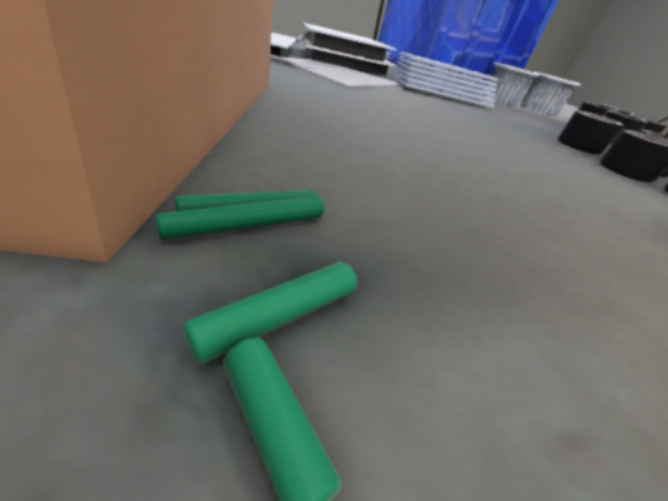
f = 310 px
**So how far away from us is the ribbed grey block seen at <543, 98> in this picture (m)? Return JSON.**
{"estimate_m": 0.623}

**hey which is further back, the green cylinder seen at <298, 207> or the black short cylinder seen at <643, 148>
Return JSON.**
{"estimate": "black short cylinder"}

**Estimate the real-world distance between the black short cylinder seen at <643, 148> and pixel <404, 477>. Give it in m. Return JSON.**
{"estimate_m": 0.446}

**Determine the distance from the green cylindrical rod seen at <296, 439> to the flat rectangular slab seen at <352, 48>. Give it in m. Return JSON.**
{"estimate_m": 0.654}

